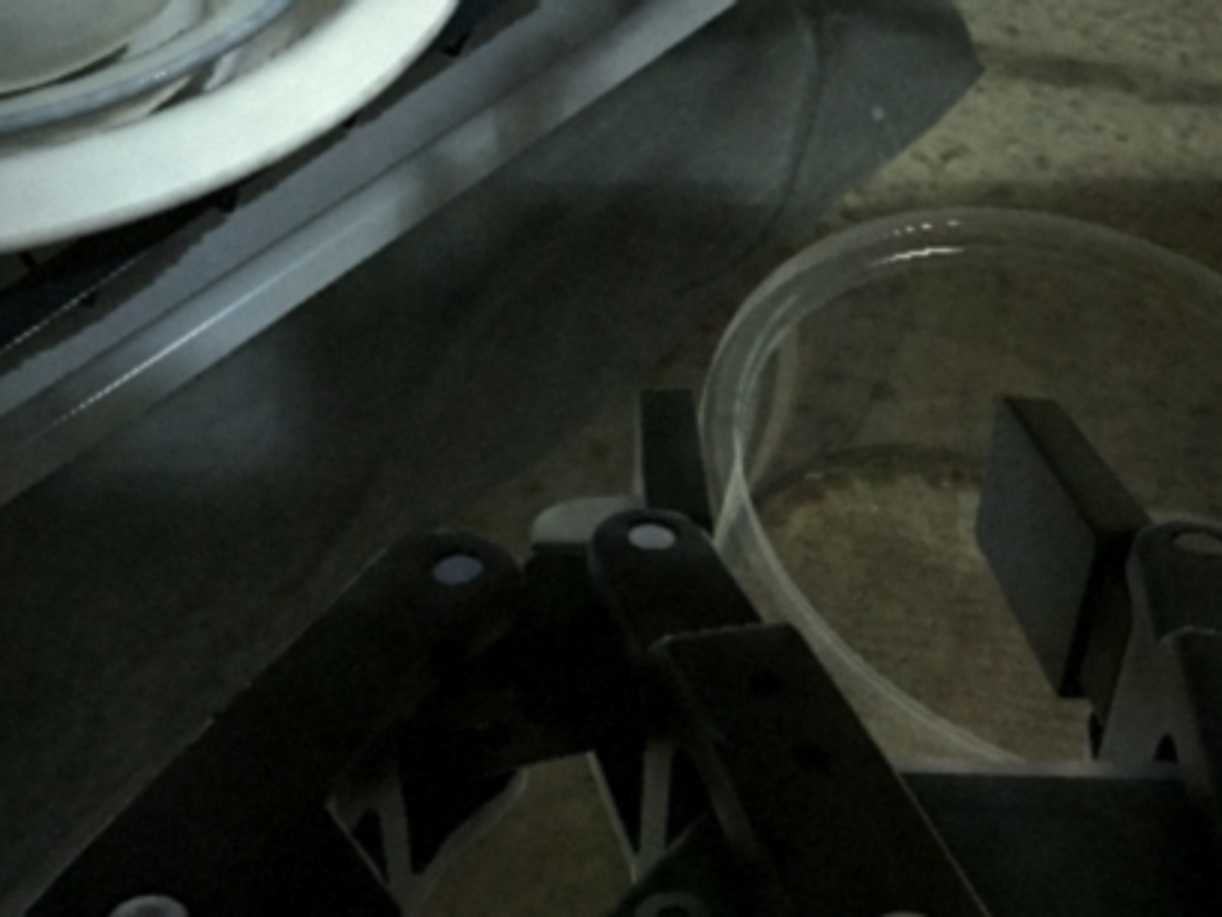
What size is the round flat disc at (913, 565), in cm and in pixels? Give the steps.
Physical size: about 2.3 cm
Edges: (869, 539), (954, 590)
Apparent size = sqrt((954 - 869)^2 + (590 - 539)^2) = 99 px
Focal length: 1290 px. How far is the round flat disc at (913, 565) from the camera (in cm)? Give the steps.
Depth = focal length * physical size / apparent size = 1290 * 2.3 / 99 = 30.0 cm
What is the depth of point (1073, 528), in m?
0.14
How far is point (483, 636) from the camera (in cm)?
11.5
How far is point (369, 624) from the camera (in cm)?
11.1
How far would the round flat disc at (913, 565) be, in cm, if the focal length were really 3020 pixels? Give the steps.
Depth = focal length * physical size / apparent size = 3020 * 2.3 / 99 = 70.2 cm
